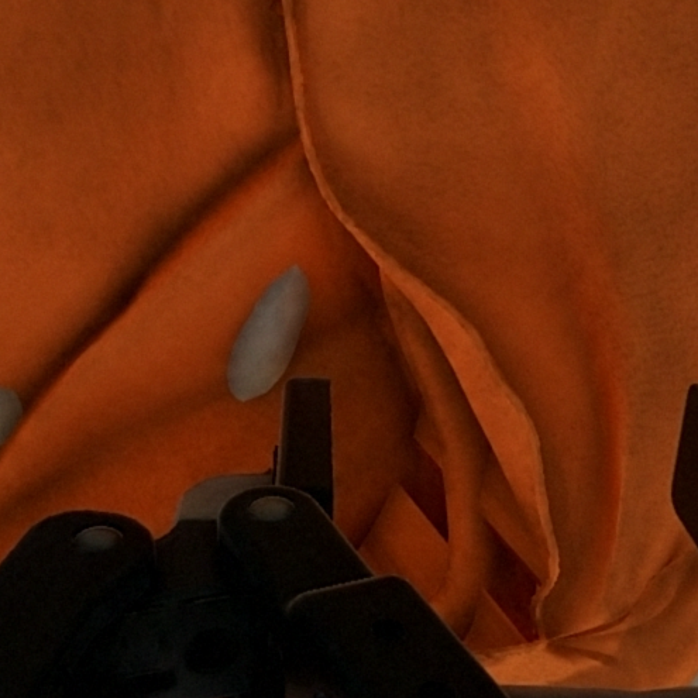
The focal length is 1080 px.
| viewer distance to the surface at column 518, row 106 | 23.4 centimetres |
| 3D distance between the surface at column 526, row 279 and the surface at column 264, row 518 | 14.1 centimetres |
| range to the surface at column 629, row 425 | 23.5 centimetres |
| closer one (the surface at column 81, row 205, the surface at column 264, row 518) | the surface at column 264, row 518 |
| distance camera to the surface at column 526, row 279 | 24.6 centimetres |
